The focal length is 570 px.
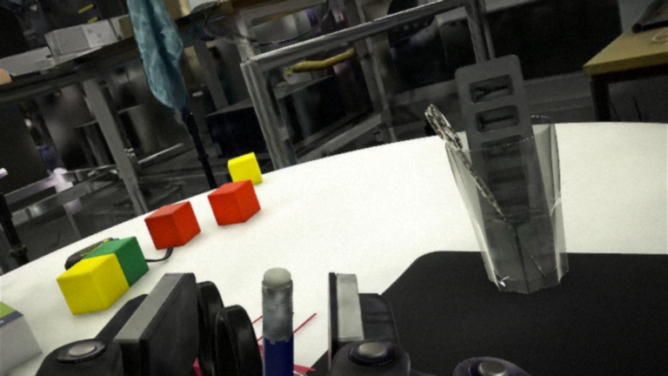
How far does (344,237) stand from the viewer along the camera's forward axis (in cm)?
65.0

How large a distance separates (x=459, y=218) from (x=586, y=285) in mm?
203

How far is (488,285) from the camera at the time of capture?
45.4 cm

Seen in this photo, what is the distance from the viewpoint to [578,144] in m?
0.723

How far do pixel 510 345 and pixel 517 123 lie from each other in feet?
0.547

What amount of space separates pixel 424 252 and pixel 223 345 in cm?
39.4

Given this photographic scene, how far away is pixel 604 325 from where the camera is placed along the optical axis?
1.197 feet

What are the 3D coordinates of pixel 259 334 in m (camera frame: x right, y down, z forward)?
(-0.064, 0.126, 0.490)

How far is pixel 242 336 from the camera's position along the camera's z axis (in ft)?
0.518

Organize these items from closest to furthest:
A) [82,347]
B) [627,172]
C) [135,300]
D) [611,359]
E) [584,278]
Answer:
1. [82,347]
2. [135,300]
3. [611,359]
4. [584,278]
5. [627,172]

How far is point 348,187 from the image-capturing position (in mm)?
835

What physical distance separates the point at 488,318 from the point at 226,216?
495 mm

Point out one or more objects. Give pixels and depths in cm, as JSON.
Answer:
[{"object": "green cube", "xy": [125, 258], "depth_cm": 69.5}, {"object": "dark blue pencil", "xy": [275, 340], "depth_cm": 13.4}, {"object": "yellow cube", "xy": [95, 280], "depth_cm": 63.6}, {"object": "metal scissors", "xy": [453, 139], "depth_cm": 41.6}, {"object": "red cube", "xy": [240, 210], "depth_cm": 80.9}]

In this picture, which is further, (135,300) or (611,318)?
(611,318)

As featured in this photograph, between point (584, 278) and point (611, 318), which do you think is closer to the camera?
point (611, 318)

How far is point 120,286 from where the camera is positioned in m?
0.673

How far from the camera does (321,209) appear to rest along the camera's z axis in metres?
0.774

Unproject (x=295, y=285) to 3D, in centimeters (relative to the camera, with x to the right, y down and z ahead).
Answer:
(-3.8, 9.7, 56.3)
